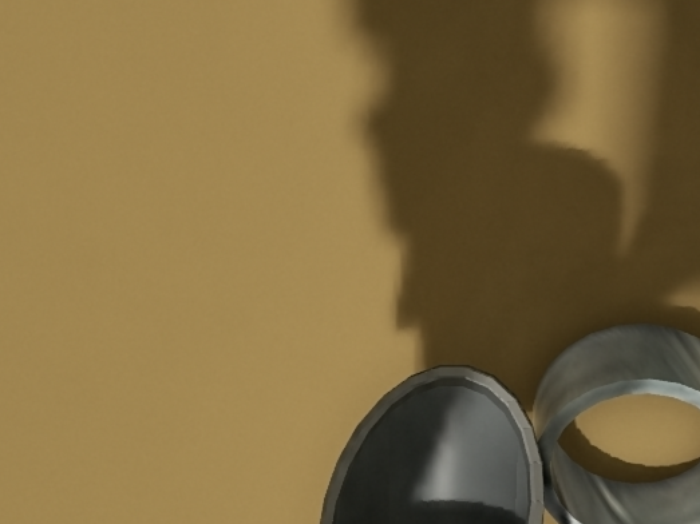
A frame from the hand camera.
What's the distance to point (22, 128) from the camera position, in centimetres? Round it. 23 cm
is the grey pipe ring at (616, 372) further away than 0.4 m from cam no
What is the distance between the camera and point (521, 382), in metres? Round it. 0.24 m
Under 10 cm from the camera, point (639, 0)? no
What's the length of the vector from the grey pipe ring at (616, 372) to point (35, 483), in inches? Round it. 3 in
